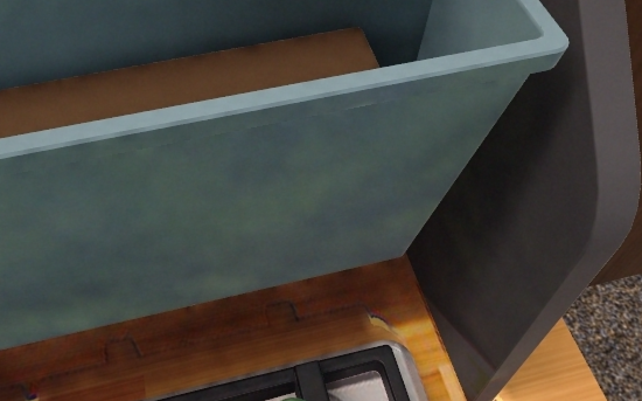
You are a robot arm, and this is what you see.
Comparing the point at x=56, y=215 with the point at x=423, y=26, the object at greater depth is the point at x=423, y=26.
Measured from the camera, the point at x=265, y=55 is 15 cm away.
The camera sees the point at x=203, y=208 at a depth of 14 cm.
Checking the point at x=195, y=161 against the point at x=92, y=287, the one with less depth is the point at x=195, y=161.
